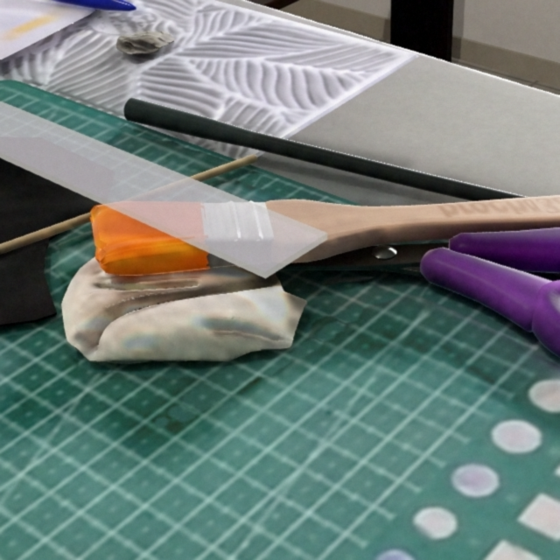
Give the depth of the dark rod at (135,105) relative to the camera. Roughly 404 mm
Give the depth of the long translucent ruler at (198,219) relative to the camera. Roughly 318 mm
Give the depth of the bamboo skewer at (37,236) relative to the camera. Roughly 342 mm
Give the depth of point (136,484) relative to the camera. Roughly 262 mm
Give the depth of point (483,264) relative to the camera. Roughly 311 mm
Give the depth of point (431,477) relative to the camera. Roughly 260 mm
Now determine: point (521,139) or the small scrap at (143,45), which is farther from the camera? The small scrap at (143,45)
